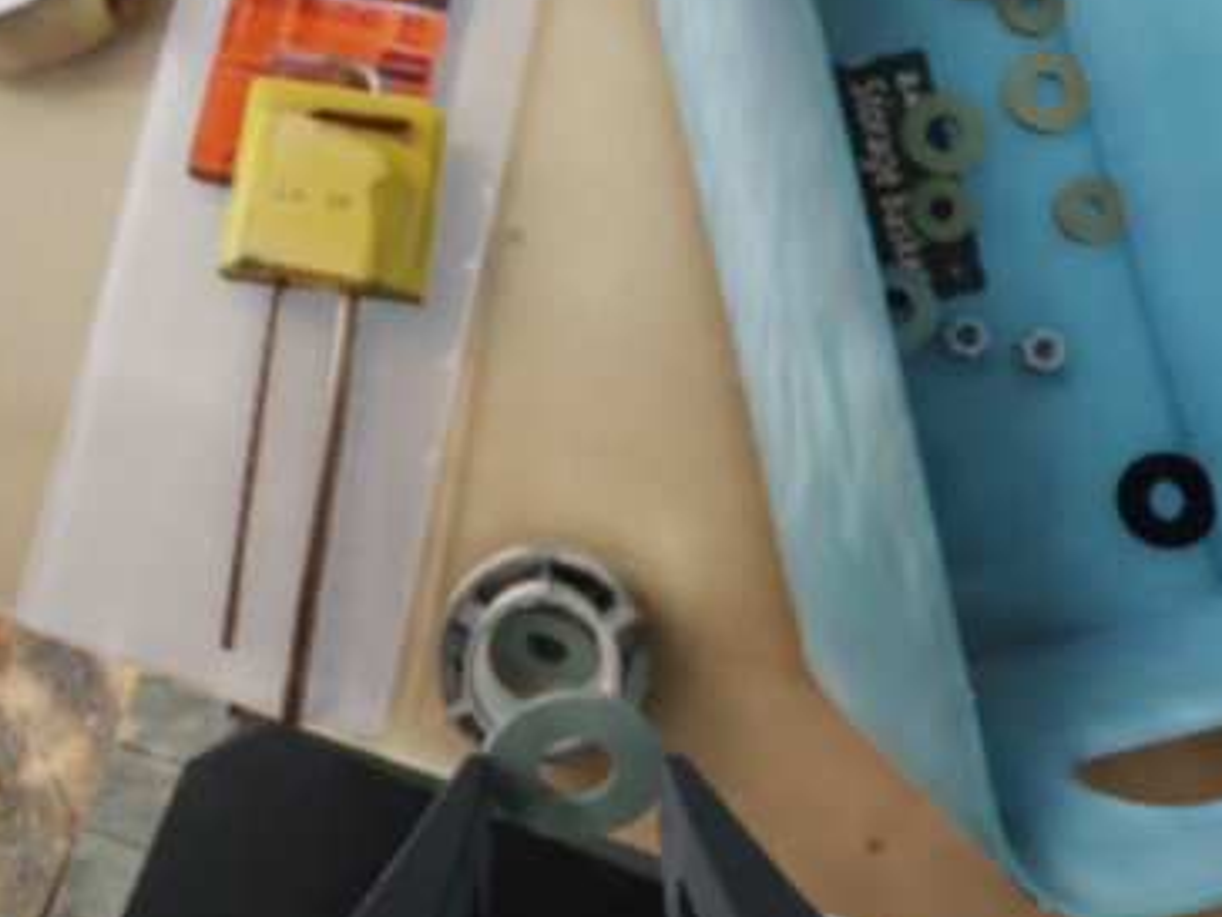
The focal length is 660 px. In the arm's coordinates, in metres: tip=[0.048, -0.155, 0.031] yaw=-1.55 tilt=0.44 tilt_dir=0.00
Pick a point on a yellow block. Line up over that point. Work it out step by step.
Yellow block: pixel (370, 169)
Going straight down, the gripper lands at: (564, 679)
Offset right in the image ≈ -0.046 m
Offset up in the image ≈ 0.119 m
Image right, in the arm's axes = (cos(yaw), sin(yaw)) = (cos(-1.55), sin(-1.55)) = (0.021, -1.000)
Image up, in the arm's axes = (-sin(yaw), cos(yaw)) = (1.000, 0.021)
Move = offset right × image right + offset up × image up = -0.046 × (0.021, -1.000) + 0.119 × (1.000, 0.021) = (0.118, 0.048) m
Goal = tip + move = (0.048, -0.155) + (0.118, 0.048) = (0.166, -0.107) m
Distance to move = √(0.118² + 0.048²) = 0.127 m
Lined up to begin with (within 0.02 m)? 0.127 ≥ 0.02, so no
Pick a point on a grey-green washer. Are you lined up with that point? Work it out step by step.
Grey-green washer: pixel (924, 310)
Going straight down, the gripper lands at: (564, 679)
Offset right in the image ≈ 0.092 m
Offset up in the image ≈ 0.091 m
Image right, in the arm's axes = (cos(yaw), sin(yaw)) = (cos(-1.55), sin(-1.55)) = (0.021, -1.000)
Image up, in the arm's axes = (-sin(yaw), cos(yaw)) = (1.000, 0.021)
Move = offset right × image right + offset up × image up = 0.092 × (0.021, -1.000) + 0.091 × (1.000, 0.021) = (0.093, -0.090) m
Goal = tip + move = (0.048, -0.155) + (0.093, -0.090) = (0.141, -0.245) m
Distance to move = √(0.093² + (-0.090)²) = 0.129 m
Lined up (within 0.02 m)? 0.129 ≥ 0.02, so no
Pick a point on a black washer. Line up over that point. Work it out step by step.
Black washer: pixel (1183, 535)
Going straight down, the gripper lands at: (564, 679)
Offset right in the image ≈ 0.155 m
Offset up in the image ≈ 0.034 m
Image right, in the arm's axes = (cos(yaw), sin(yaw)) = (cos(-1.55), sin(-1.55)) = (0.021, -1.000)
Image up, in the arm's axes = (-sin(yaw), cos(yaw)) = (1.000, 0.021)
Move = offset right × image right + offset up × image up = 0.155 × (0.021, -1.000) + 0.034 × (1.000, 0.021) = (0.037, -0.154) m
Goal = tip + move = (0.048, -0.155) + (0.037, -0.154) = (0.085, -0.309) m
Distance to move = √(0.037² + (-0.154)²) = 0.158 m
Lined up to begin with (within 0.02 m)? 0.158 ≥ 0.02, so no
